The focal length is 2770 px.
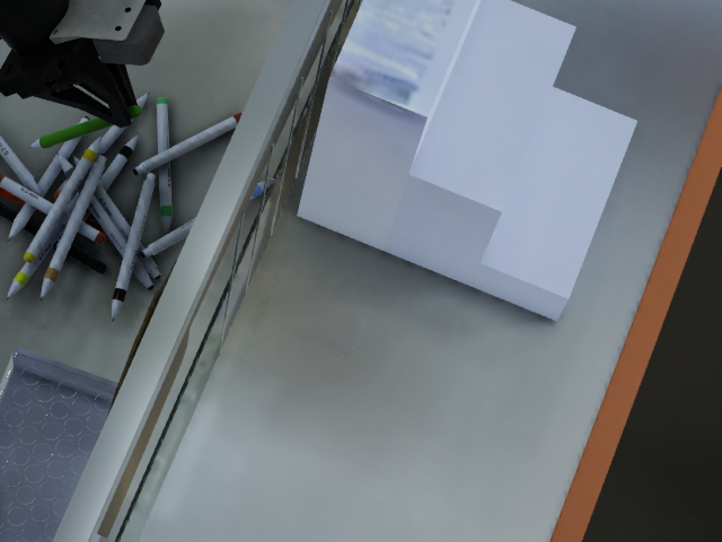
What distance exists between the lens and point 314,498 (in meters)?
2.29

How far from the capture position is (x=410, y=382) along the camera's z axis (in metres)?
2.33

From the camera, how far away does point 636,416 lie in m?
3.31

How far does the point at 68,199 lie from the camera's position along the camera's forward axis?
7.609 feet

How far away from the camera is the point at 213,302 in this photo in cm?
234.1

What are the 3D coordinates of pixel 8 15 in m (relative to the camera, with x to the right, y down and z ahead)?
(-0.262, -0.190, 2.054)

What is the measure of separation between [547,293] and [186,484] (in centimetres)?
34.1

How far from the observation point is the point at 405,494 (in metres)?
2.30

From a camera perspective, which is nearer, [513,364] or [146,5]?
[146,5]

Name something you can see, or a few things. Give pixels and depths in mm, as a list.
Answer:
- white display stand [484,146]: 2211 mm
- green pen [46,142]: 2195 mm
- white pen [23,172]: 2337 mm
- white marker [42,204]: 2325 mm

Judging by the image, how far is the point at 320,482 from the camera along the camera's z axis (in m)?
2.30

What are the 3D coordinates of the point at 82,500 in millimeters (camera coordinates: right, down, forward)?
(-187, 154, 1860)

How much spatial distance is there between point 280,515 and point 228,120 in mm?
349

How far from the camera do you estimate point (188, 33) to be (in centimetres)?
242.0

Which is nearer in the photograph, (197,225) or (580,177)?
(197,225)

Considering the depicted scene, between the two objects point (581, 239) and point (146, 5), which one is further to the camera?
point (581, 239)

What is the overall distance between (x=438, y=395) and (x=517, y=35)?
315mm

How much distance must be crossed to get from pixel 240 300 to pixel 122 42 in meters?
0.37
